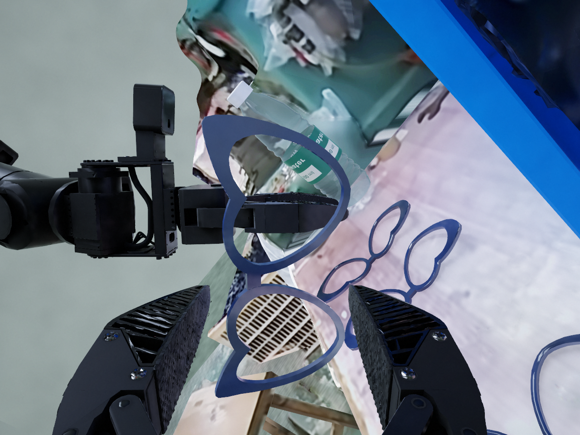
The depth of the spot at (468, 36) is 16.7cm.
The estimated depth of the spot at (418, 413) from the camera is 11.0cm.
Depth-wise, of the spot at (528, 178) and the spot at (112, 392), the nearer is the spot at (112, 392).
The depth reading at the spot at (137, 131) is 39.9cm.
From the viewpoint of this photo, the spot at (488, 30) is 34.0cm away.
